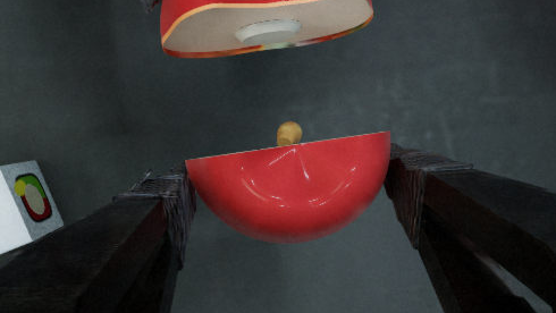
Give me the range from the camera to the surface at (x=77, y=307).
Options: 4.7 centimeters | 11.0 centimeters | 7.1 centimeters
7.1 centimeters
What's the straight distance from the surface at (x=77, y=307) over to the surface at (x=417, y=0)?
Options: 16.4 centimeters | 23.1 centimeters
23.1 centimeters
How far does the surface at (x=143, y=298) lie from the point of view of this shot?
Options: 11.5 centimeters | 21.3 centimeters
11.5 centimeters
